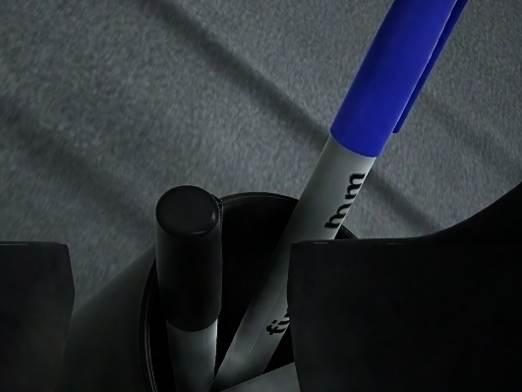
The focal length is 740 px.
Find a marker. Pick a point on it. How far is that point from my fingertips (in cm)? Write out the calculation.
Where the fingertips would meet: at (180, 266), depth ≈ 12.1 cm
Marker: at (179, 264), depth ≈ 13.4 cm
Forward = object depth - fingertip depth = 13.4 - 12.1 = 1.3 cm
Right of the fingertips ≈ -0.1 cm
Down from the fingertips ≈ 0.1 cm
Distance = √(forward² + right² + down²) = √(1.3² + (-0.1)² + 0.1²) = 1.3 cm
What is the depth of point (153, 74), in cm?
32.8
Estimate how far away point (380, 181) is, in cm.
37.8
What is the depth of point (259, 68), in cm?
36.5
